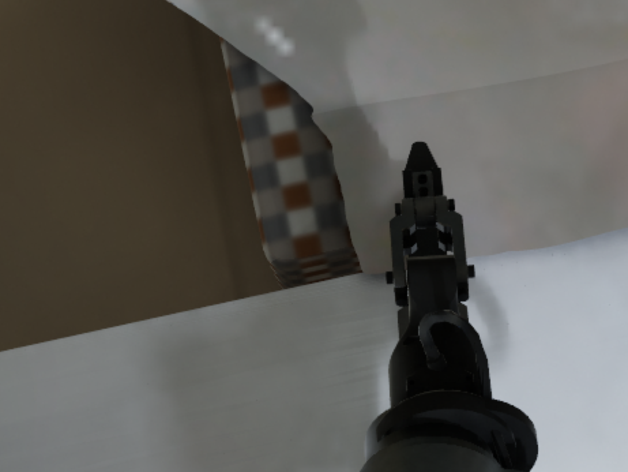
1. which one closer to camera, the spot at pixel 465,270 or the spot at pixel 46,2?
spot at pixel 465,270
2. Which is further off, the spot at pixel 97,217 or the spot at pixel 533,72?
spot at pixel 97,217
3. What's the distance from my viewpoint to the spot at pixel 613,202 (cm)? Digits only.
135
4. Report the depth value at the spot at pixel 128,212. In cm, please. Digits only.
216
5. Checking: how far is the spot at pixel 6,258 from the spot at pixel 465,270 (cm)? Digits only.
102
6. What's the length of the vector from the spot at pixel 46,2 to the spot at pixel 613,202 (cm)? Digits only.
96
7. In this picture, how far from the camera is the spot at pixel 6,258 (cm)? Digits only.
216
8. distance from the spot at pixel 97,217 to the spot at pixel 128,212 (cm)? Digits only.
3
